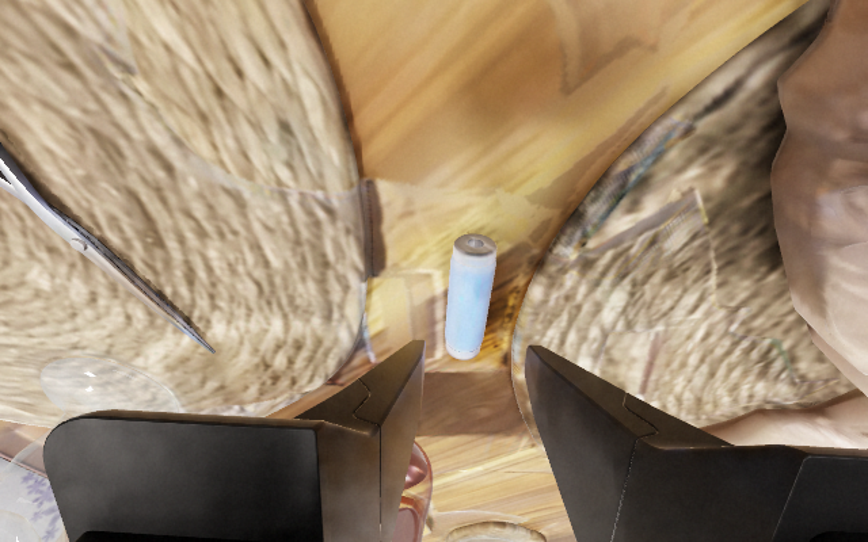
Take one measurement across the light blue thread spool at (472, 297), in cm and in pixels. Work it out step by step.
Real span ≈ 1.6 cm
Edges: (448, 293), (489, 300)
Span in pixels = √((489 - 448)² + (300 - 293)²) = 42 px
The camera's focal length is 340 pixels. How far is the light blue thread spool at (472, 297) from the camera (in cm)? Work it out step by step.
Depth = focal length · real span / span in pixels = 340 · 1.6 / 42 = 13.0 cm
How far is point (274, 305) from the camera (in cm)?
14.8
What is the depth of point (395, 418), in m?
0.07
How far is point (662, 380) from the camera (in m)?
0.16
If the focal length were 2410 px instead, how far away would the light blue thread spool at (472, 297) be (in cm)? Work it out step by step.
Depth = focal length · real span / span in pixels = 2410 · 1.6 / 42 = 91.8 cm
